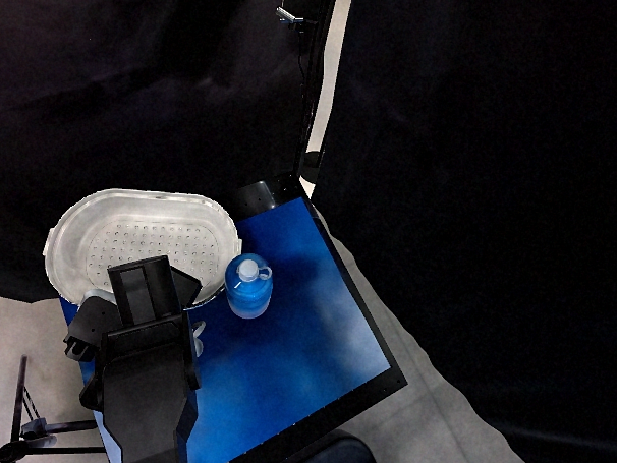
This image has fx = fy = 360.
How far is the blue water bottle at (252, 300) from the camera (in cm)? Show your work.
Real size ≈ 6.5 cm
Edges: (228, 302), (269, 300)
Size in pixels = √((269 - 228)² + (302 - 300)²) = 41 px
Distance = focal length · real size / size in pixels = 360 · 6.5 / 41 = 57.1 cm
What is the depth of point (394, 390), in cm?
66.5
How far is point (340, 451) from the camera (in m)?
1.07
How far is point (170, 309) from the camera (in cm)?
36.0
